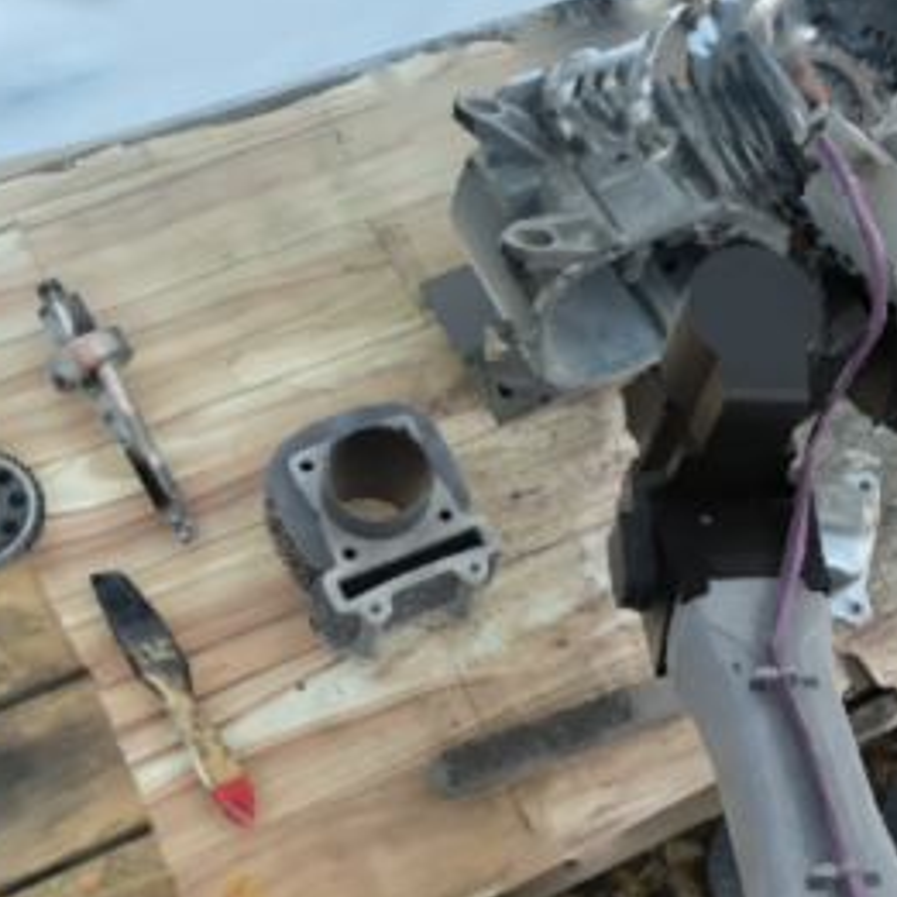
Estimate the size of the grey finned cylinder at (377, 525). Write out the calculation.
Actual size ≈ 12.6 cm
Edges: (328, 416), (421, 622)
Size in pixels = √((421 - 328)² + (622 - 416)²) = 226 px
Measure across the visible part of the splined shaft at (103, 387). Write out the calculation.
Actual size ≈ 17.1 cm
Edges: (49, 278), (182, 545)
Size in pixels = √((182 - 49)² + (545 - 278)²) = 298 px
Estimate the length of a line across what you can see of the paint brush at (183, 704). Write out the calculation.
Actual size ≈ 16.3 cm
Edges: (103, 571), (254, 822)
Size in pixels = √((254 - 103)² + (822 - 571)²) = 293 px
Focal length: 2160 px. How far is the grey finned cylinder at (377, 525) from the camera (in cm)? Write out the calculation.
Depth = focal length × actual size / size in pixels = 2160 × 12.6 / 226 = 120.4 cm
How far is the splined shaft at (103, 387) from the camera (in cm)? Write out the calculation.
Depth = focal length × actual size / size in pixels = 2160 × 17.1 / 298 = 123.9 cm
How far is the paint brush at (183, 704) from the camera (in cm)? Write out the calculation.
Depth = focal length × actual size / size in pixels = 2160 × 16.3 / 293 = 120.2 cm
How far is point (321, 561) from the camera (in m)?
1.151
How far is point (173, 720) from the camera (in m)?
1.148
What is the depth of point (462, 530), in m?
1.170
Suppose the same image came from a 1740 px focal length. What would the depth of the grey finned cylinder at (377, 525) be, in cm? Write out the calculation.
Depth = focal length × actual size / size in pixels = 1740 × 12.6 / 226 = 97.0 cm
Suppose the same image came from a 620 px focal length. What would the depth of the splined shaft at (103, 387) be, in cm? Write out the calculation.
Depth = focal length × actual size / size in pixels = 620 × 17.1 / 298 = 35.6 cm
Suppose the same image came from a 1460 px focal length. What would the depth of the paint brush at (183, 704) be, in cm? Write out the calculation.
Depth = focal length × actual size / size in pixels = 1460 × 16.3 / 293 = 81.2 cm
